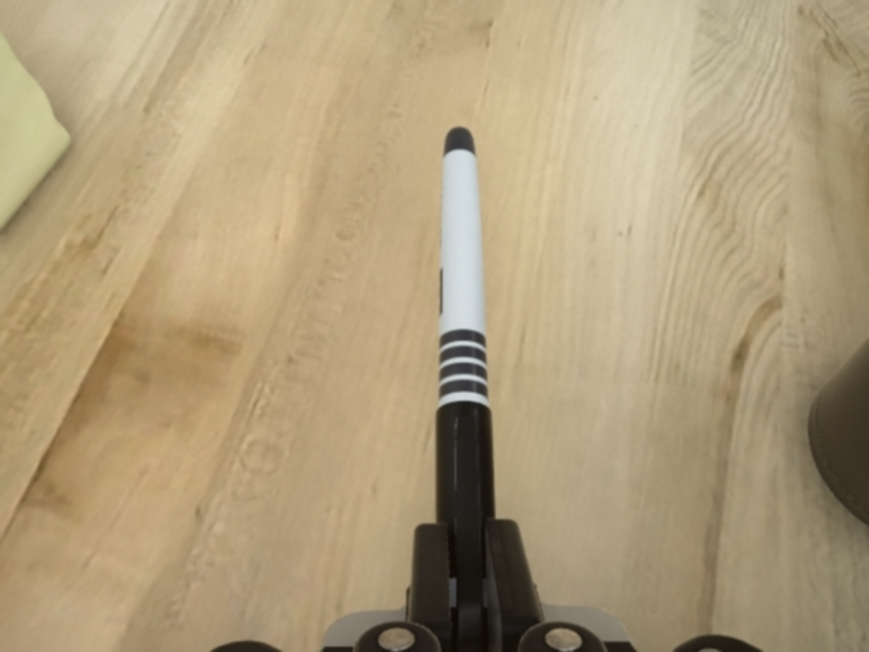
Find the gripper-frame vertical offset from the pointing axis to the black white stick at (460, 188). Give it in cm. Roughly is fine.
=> Go 7 centimeters up.
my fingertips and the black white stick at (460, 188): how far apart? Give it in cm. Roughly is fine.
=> That's about 9 centimeters.
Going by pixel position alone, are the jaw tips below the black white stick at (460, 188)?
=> Yes.
